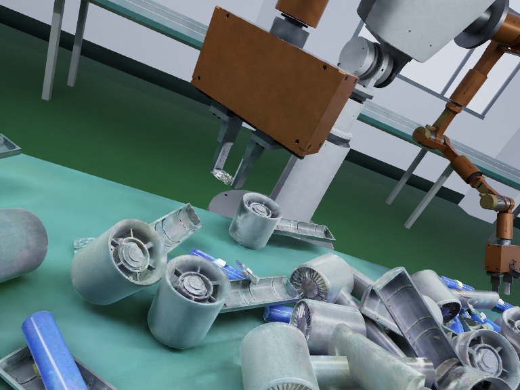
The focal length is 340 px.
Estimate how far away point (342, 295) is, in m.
0.353
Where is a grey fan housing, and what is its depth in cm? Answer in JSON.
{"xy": [252, 230], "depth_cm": 40.3}
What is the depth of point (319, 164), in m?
1.098
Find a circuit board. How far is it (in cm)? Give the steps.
Location: (220, 175)
Edges: (214, 169), (231, 182)
Size in the image = √((231 - 214)² + (182 - 169)²) = 21 px
Actual size ≈ 2.6 cm
Distance from the camera = focal length × actual size / size in the image = 340 × 2.6 / 21 = 42.1 cm
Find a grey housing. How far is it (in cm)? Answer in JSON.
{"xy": [197, 287], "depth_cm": 26.3}
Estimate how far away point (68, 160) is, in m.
1.733
